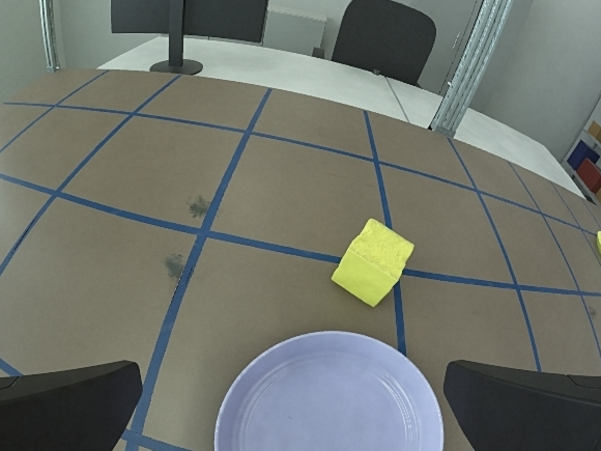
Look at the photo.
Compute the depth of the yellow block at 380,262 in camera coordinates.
roughly 11.0 inches
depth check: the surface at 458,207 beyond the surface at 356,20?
no
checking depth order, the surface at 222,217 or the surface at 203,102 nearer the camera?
the surface at 222,217
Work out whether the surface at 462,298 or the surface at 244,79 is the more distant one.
the surface at 244,79
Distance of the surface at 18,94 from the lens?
roughly 18.2 inches
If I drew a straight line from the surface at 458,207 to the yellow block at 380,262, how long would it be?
roughly 11.8 inches
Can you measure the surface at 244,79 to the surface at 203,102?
roughly 16.2 inches
